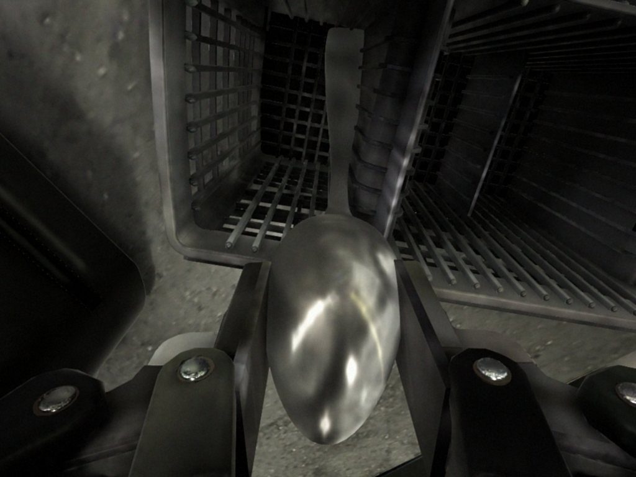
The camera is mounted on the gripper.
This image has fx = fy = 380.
In this picture, how far from the camera is the dark grey cutlery basket @ (x=597, y=127)? Use centimetres. Return JSON.
=> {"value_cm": 15.7}
Determine whether the spot at pixel (x=510, y=161) is positioned farther from the camera than the spoon @ (x=320, y=304). Return JSON.
=> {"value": true}
the depth at the spot at pixel (x=579, y=99)? Use centimetres. Return JSON.
=> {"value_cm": 17.0}
Tell me if the spot at pixel (x=624, y=360) is farther away than the spot at pixel (x=541, y=133). Return JSON.
=> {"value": true}
